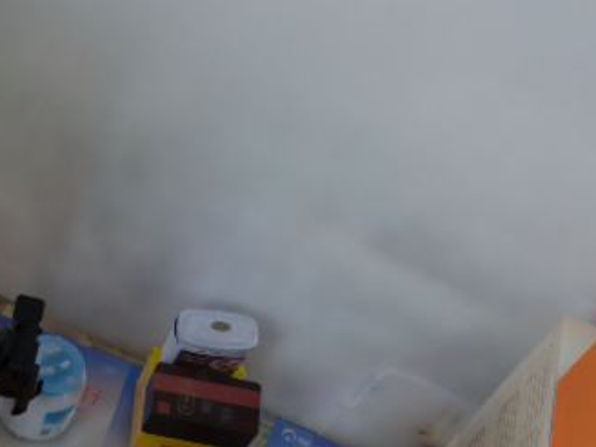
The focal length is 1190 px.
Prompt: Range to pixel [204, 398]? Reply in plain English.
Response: 2.13 metres from the camera.

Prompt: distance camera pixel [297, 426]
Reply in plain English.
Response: Looks like 2.41 metres.

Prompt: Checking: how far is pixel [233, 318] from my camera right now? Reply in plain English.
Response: I'd estimate 2.17 metres.

